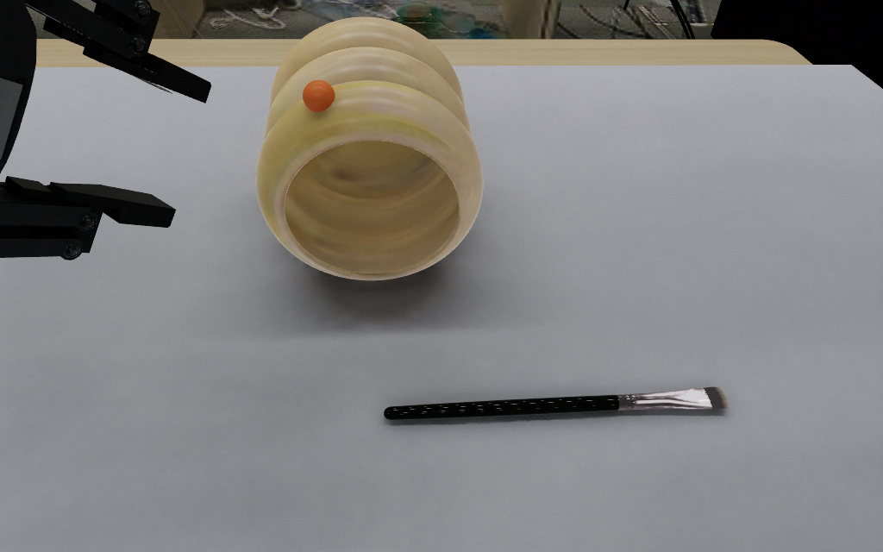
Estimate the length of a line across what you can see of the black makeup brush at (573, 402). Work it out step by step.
Real size ≈ 14.8 cm
Edge pixels: (384, 409), (725, 397)
Size in pixels = √((725 − 384)² + (409 − 397)²) = 341 px
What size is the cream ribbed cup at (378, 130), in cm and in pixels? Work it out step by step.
Real size ≈ 12.8 cm
Edge pixels: (350, 278), (400, 23)
Size in pixels = √((400 − 350)² + (278 − 23)²) = 260 px
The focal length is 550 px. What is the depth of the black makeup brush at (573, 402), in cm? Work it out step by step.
Distance from the camera = focal length × real size ÷ size in pixels = 550 × 14.8 ÷ 341 = 23.9 cm
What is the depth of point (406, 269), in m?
0.272
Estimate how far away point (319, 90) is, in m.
0.209
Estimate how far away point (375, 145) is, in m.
0.329
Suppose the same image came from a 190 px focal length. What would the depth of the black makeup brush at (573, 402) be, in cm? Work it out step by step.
Distance from the camera = focal length × real size ÷ size in pixels = 190 × 14.8 ÷ 341 = 8.2 cm
